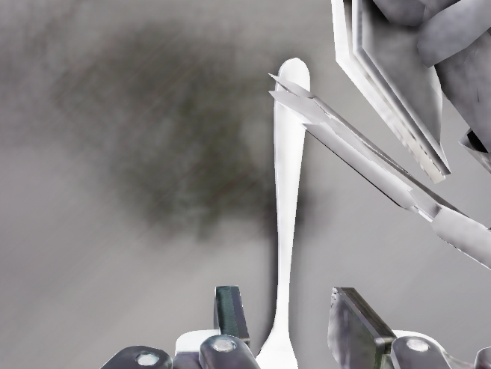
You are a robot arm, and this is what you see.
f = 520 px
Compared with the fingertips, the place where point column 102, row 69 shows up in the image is higher.
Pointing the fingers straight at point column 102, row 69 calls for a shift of 6.3 cm to the left and 7.8 cm up.
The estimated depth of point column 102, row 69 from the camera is 19.9 cm.
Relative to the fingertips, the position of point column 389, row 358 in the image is lower.
